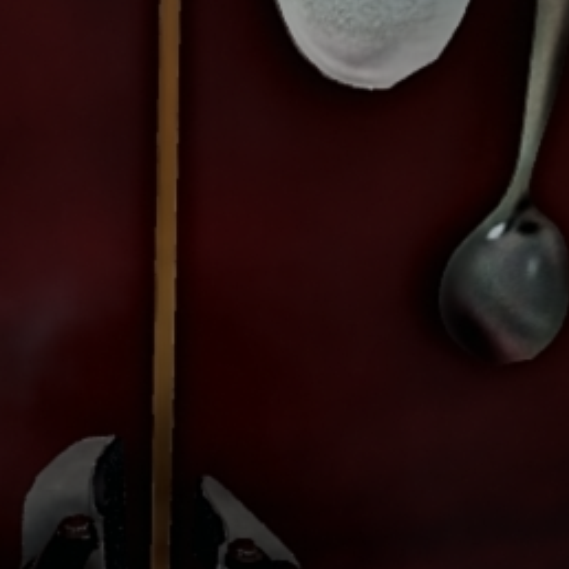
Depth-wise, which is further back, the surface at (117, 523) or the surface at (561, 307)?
That would be the surface at (561, 307).
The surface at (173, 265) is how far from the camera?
Roughly 15 centimetres from the viewpoint.
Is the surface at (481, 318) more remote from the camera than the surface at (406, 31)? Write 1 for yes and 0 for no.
1
